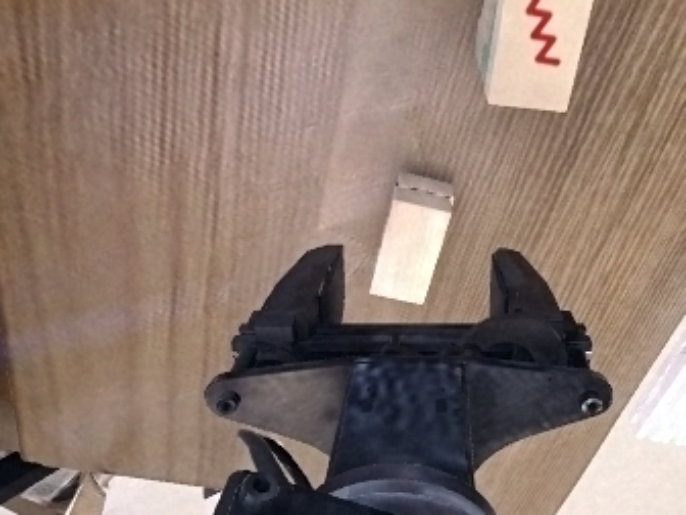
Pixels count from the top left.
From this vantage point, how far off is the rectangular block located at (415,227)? About 27.5 centimeters
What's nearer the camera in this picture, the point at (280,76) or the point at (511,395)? The point at (511,395)
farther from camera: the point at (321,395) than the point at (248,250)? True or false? False
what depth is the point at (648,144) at About 26.2 centimeters
